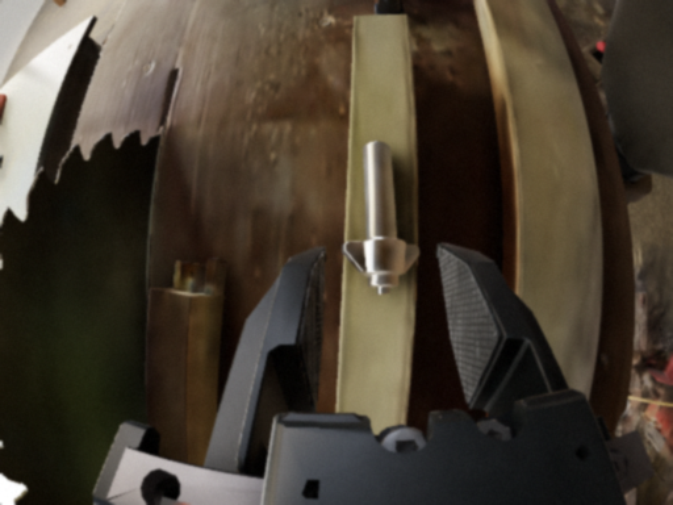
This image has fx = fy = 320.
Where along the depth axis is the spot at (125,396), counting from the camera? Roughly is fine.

around 0.18 metres

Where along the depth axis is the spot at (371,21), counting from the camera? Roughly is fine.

around 0.15 metres

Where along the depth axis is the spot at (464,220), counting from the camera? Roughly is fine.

around 0.19 metres

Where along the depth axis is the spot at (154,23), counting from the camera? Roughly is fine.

around 0.26 metres

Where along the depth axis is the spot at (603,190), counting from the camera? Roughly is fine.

around 0.17 metres

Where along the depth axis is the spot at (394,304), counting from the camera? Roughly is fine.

around 0.13 metres

